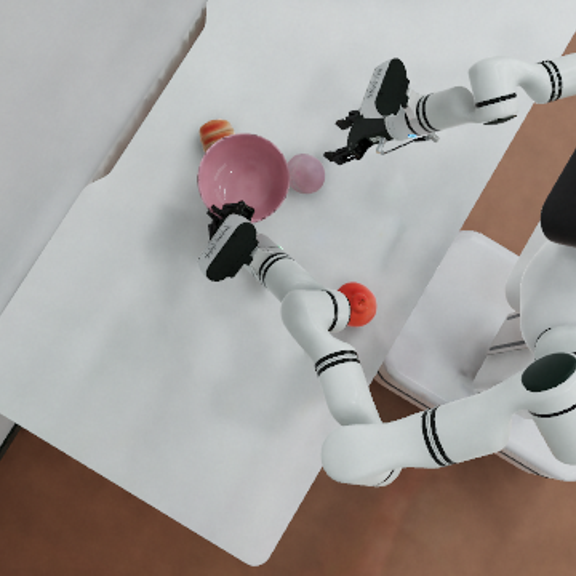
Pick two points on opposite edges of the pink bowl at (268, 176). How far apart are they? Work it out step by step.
Physical span ≈ 14.9 cm
Edge pixels: (198, 170), (289, 184)
Span in pixels = √((289 - 198)² + (184 - 170)²) = 92 px
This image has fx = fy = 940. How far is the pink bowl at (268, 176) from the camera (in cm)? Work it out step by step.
Depth = focal length · physical span / span in pixels = 940 · 14.9 / 92 = 152.2 cm
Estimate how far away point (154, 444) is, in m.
1.583
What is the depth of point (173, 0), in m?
1.502
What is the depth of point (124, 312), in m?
1.607
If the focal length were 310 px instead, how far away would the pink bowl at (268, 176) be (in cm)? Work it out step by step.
Depth = focal length · physical span / span in pixels = 310 · 14.9 / 92 = 50.2 cm
